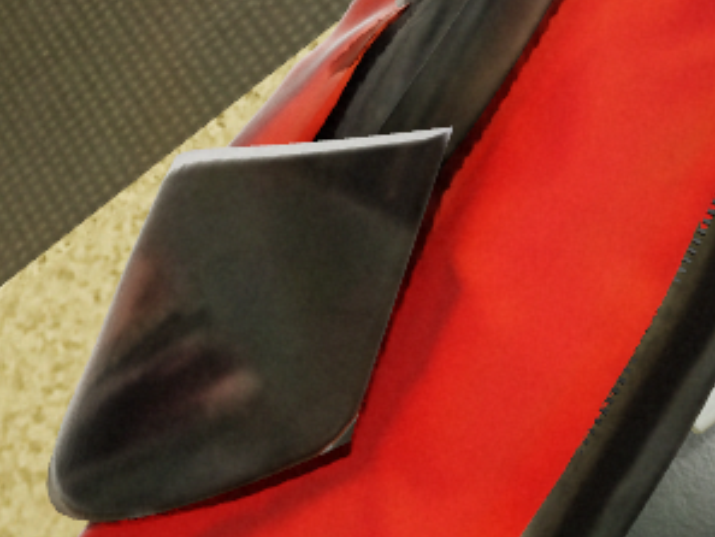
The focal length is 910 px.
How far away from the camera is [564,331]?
133 millimetres

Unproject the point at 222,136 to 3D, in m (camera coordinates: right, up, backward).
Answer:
(-0.054, 0.053, -0.372)

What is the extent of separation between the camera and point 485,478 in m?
0.129

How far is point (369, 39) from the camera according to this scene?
16.9cm

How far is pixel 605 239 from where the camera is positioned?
135 millimetres

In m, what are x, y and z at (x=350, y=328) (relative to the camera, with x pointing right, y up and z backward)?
(-0.001, -0.009, -0.136)

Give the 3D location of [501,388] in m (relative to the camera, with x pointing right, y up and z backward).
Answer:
(0.021, -0.018, -0.133)

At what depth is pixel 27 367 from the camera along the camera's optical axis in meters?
0.374

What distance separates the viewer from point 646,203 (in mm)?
135

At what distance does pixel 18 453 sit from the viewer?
0.366 meters

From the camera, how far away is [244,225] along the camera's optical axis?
0.482ft

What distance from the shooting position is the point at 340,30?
0.208 m
